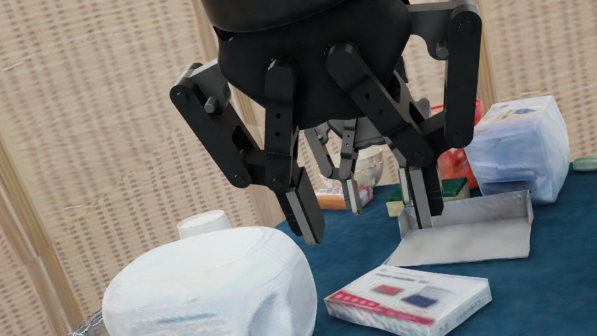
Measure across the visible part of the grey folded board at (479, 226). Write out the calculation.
Physical size ~ 15.7 cm
Edges: (400, 233), (531, 223)
Size in pixels = sqrt((531 - 400)**2 + (233 - 223)**2) = 131 px
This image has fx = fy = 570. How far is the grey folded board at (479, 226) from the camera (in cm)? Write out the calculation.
Distance = focal length * physical size / size in pixels = 570 * 15.7 / 131 = 68.3 cm
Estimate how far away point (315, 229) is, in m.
0.299
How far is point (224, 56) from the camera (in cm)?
24.2
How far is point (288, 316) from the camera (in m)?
0.429
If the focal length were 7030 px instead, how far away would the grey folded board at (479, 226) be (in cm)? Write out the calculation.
Distance = focal length * physical size / size in pixels = 7030 * 15.7 / 131 = 842.5 cm
